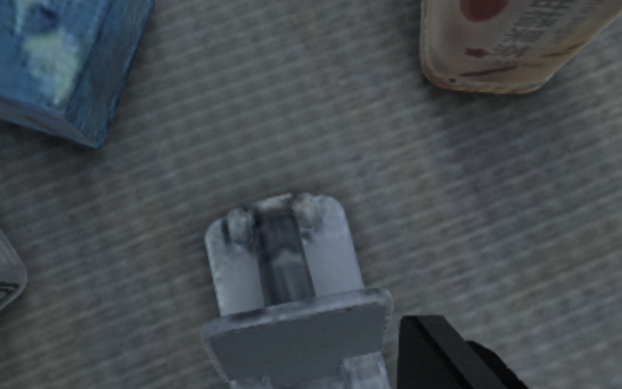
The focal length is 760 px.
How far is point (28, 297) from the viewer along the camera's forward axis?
13.71 inches

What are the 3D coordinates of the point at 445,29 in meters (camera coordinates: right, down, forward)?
(0.055, -0.068, 0.320)

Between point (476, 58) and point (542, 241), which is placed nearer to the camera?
point (476, 58)

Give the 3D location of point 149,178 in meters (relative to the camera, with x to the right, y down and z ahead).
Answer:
(-0.078, -0.008, 0.360)

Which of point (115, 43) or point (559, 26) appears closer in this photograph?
point (559, 26)

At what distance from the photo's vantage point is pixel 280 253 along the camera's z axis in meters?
0.32

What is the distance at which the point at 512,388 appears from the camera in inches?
4.96

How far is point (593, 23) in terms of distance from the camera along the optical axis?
28.5cm

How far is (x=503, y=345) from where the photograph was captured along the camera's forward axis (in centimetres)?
35.6

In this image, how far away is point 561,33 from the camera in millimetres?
294

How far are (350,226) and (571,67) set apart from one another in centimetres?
13.2

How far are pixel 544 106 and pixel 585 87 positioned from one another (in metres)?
0.02

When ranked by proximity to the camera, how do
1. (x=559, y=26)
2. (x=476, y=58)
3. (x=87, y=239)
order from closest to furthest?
1. (x=559, y=26)
2. (x=476, y=58)
3. (x=87, y=239)

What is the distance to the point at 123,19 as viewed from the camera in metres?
0.33

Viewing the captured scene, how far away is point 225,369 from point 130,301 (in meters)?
0.09

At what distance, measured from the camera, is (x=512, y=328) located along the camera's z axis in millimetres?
357

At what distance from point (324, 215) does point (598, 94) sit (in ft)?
0.47
